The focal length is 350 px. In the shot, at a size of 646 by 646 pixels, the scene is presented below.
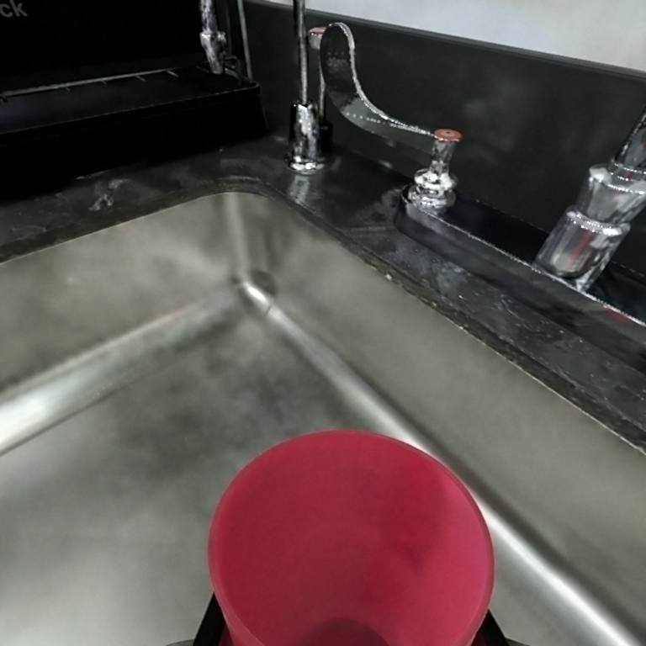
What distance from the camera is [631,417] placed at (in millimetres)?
166

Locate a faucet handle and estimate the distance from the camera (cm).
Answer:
[379, 123], 24.5 cm

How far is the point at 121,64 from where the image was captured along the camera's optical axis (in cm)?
28.1

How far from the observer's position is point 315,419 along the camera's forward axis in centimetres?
32.2

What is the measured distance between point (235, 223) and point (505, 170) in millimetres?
243

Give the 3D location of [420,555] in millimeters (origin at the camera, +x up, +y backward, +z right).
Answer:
(-85, -129, 36)

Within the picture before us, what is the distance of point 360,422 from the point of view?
1.044 ft

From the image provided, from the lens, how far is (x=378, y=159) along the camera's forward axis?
35.0 cm

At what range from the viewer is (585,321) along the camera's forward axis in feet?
0.637

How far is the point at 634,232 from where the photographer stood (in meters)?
0.221

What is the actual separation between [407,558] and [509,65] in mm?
291

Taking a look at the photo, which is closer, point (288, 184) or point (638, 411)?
point (638, 411)

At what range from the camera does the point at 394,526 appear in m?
0.137

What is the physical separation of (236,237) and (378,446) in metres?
0.290

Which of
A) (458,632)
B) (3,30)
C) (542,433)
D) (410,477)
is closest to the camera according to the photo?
(458,632)

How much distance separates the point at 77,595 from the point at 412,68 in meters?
0.450

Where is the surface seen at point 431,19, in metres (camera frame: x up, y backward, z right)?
(0.234, -0.271, 0.084)

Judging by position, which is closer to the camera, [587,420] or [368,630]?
[368,630]
